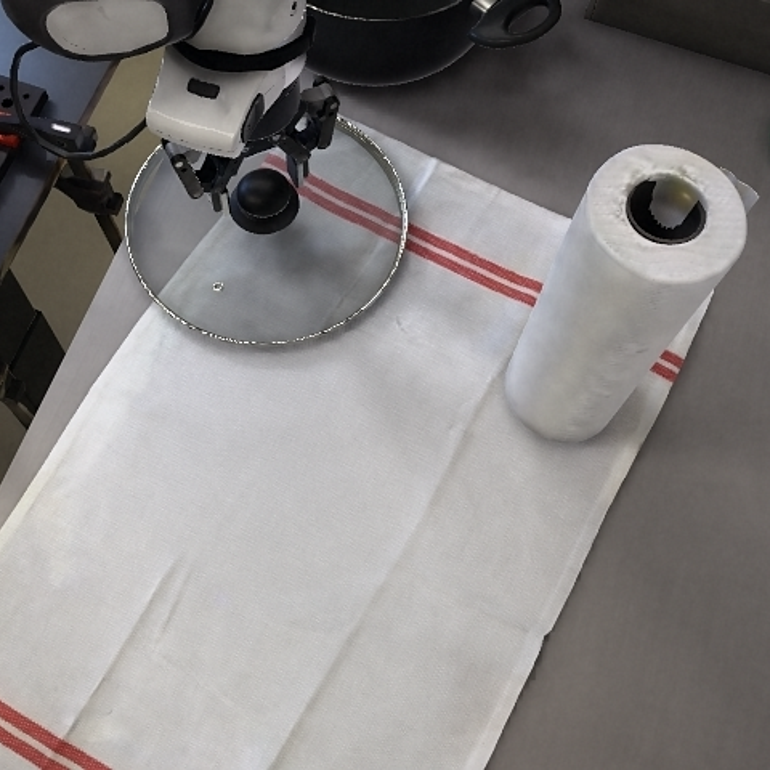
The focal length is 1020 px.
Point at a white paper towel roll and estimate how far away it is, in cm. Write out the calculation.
Position in the image: (623, 231)
Endpoints: (553, 263), (681, 327)
Apparent span = sqrt((681 - 553)^2 + (327 - 263)^2) = 143 px
Physical span: about 8.7 cm
Depth = focal length * physical span / apparent span = 1020 * 8.7 / 143 = 62.1 cm
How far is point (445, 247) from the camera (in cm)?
89.3
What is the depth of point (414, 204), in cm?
90.8
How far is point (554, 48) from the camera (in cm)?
97.6
